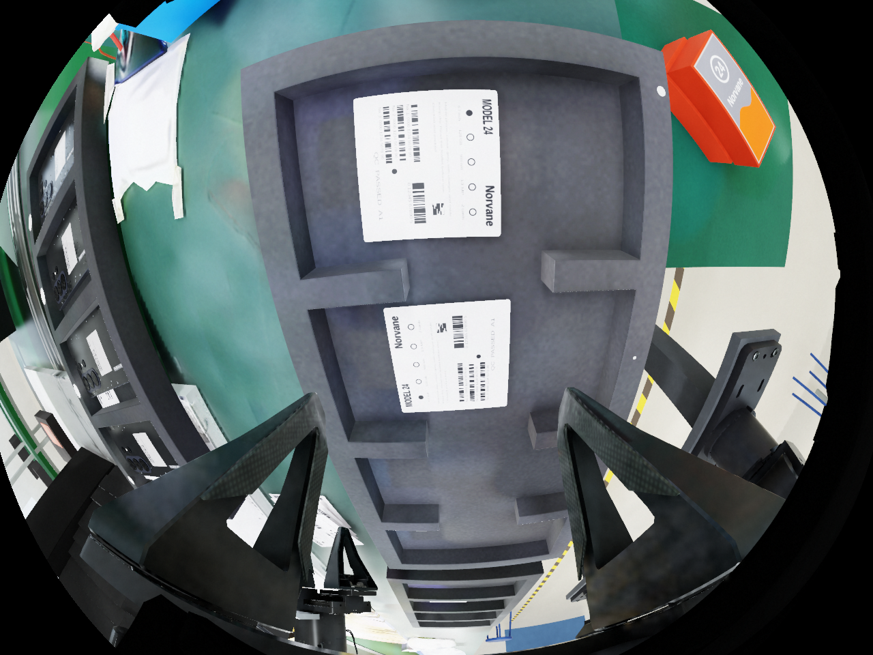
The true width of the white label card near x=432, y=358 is 72 millimeters.
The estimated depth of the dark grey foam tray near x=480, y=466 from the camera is 239 millimeters.
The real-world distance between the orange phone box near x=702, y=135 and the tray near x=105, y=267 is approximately 675 millimeters.
